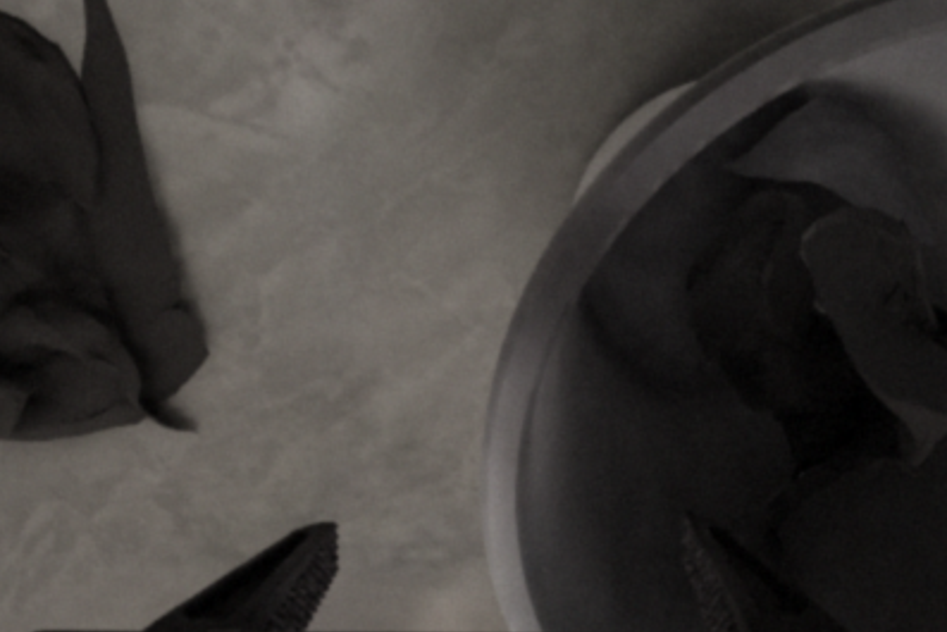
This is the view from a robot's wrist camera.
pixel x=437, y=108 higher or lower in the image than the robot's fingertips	Higher
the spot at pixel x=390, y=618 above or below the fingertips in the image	Below
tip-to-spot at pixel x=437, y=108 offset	Left 1.9 inches, up 4.5 inches, forward 9.1 inches
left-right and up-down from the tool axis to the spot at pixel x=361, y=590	Left 4.3 inches, down 6.7 inches
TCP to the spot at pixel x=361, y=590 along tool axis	11.2 inches
